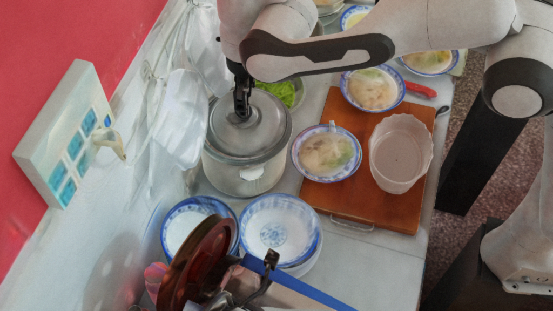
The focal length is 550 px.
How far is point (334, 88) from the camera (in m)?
1.549
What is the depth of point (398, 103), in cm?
146.3
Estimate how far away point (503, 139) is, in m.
1.794
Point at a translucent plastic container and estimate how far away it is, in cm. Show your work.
Position in the image: (402, 129)
Edge pixels: (368, 155), (433, 152)
Apparent size = √((433 − 368)² + (155 − 152)²) = 65 px
Physical size ≈ 16.0 cm
Depth = focal length × physical size / apparent size = 550 × 16.0 / 65 = 135.4 cm
